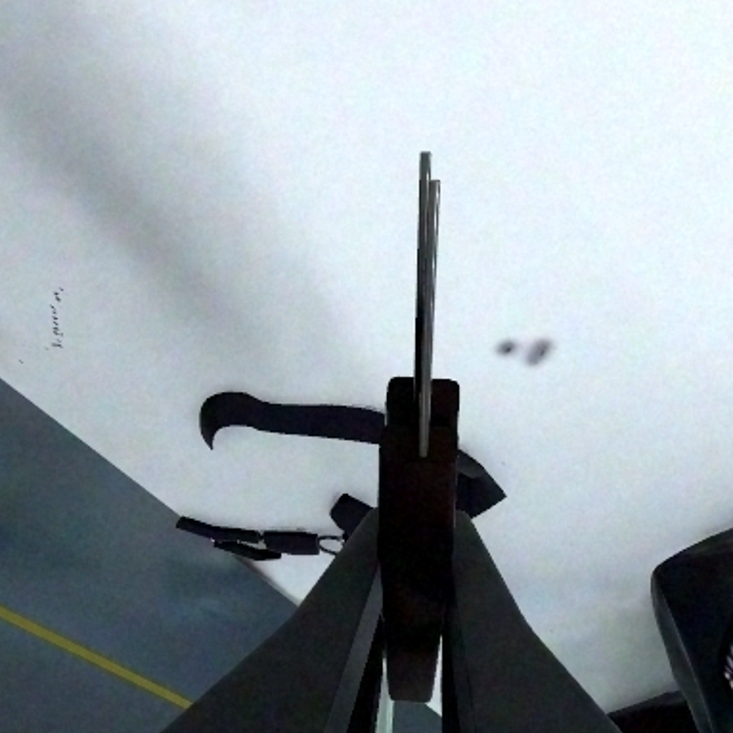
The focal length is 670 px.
What distance separates the black strap at x=297, y=416 from the camera? Measure in cm. Number only.
Answer: 24.1
How far is the dark brown thread snips at x=416, y=498 from me, looking through this camera? Measure in cm. Number only.
Answer: 7.8
Of the point at x=249, y=399 and the point at x=289, y=550, which sits deeper in the scene?
Answer: point at x=289, y=550
Tell me which of the point at x=494, y=686 and the point at x=703, y=651 sits nearer to the lens.
Answer: point at x=494, y=686
Depth to the point at x=414, y=408, please. Measure in cm. Number only.
Answer: 7.9
What depth does the camera see the point at x=475, y=483 at? Measure in cm. Number only.
Answer: 24.9
